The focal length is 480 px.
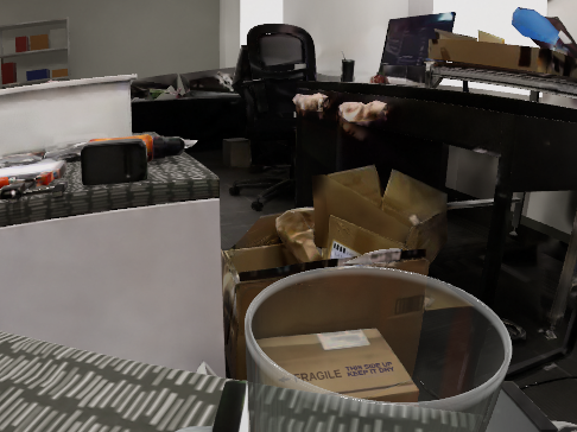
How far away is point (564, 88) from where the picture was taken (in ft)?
4.29

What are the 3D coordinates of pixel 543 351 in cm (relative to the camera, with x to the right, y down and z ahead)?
(81.3, 40.3, 133.9)

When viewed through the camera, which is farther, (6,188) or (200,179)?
(200,179)

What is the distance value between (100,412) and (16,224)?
60.7 centimetres

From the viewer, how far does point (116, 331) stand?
823mm

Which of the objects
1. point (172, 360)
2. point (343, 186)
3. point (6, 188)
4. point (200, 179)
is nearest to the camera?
point (6, 188)

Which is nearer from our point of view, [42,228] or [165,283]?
[42,228]

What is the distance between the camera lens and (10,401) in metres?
0.22

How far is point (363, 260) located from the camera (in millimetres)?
1012

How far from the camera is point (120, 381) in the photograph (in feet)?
0.80

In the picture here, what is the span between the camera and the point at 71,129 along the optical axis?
1.09m

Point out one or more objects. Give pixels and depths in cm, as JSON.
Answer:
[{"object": "orange drill", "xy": [107, 154], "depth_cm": 76.1}]

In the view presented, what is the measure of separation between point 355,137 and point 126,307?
1113 millimetres

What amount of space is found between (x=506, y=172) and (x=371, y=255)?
35.1 cm

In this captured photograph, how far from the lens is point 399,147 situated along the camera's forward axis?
1.78 m

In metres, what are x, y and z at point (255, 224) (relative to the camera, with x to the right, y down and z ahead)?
(-0.091, 0.025, 1.347)

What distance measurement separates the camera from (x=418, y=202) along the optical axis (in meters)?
1.41

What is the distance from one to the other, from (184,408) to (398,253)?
86.2cm
